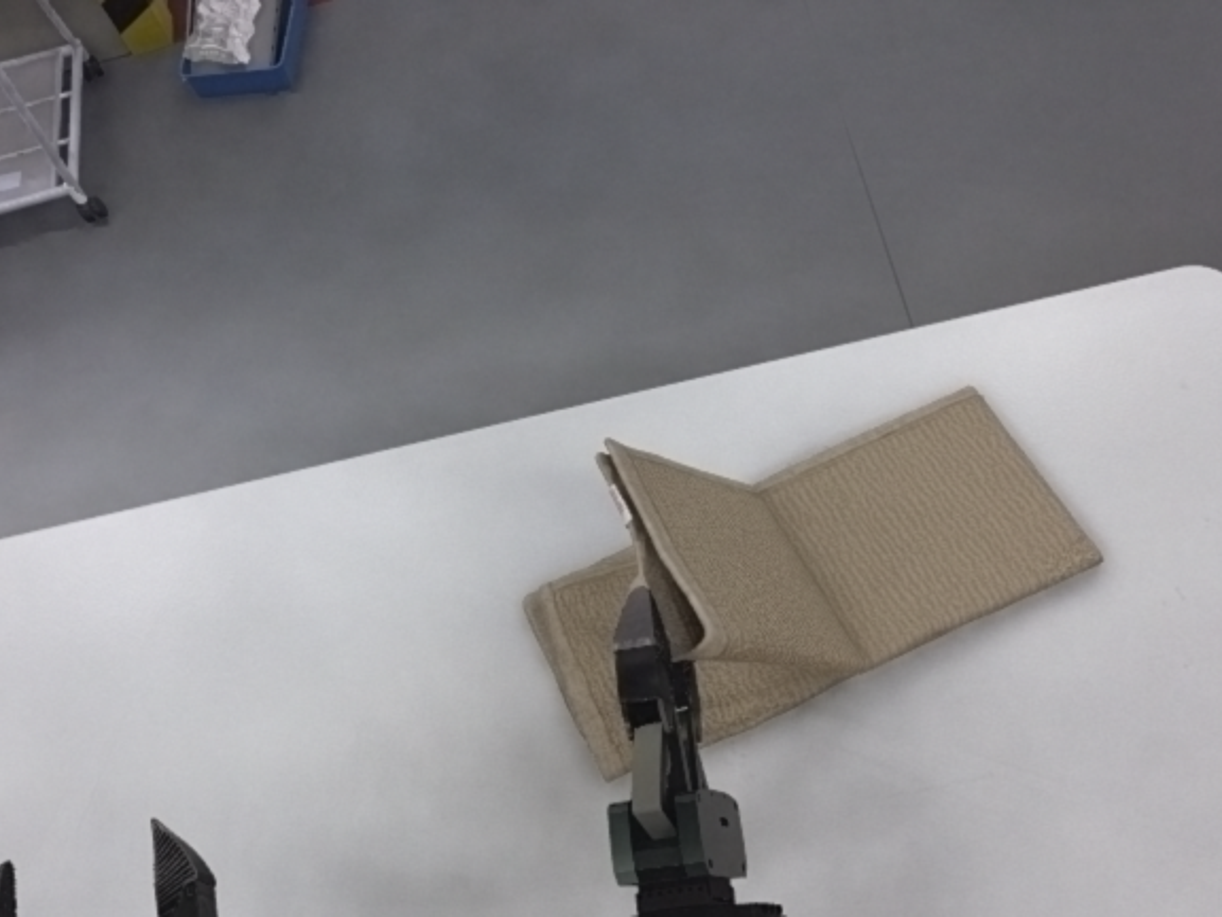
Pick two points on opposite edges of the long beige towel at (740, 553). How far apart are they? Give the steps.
True span ~ 39.5 cm
Edge pixels: (541, 648), (1005, 428)
Span in the image = sqrt((1005 - 541)**2 + (648 - 428)**2) = 514 px
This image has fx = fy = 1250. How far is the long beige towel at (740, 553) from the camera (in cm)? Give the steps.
Depth = focal length * true span / span in the image = 1250 * 39.5 / 514 = 96.1 cm
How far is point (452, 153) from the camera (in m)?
2.29
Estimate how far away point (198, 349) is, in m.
2.20
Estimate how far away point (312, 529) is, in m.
1.06
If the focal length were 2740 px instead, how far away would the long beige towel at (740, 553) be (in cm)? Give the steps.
Depth = focal length * true span / span in the image = 2740 * 39.5 / 514 = 210.6 cm
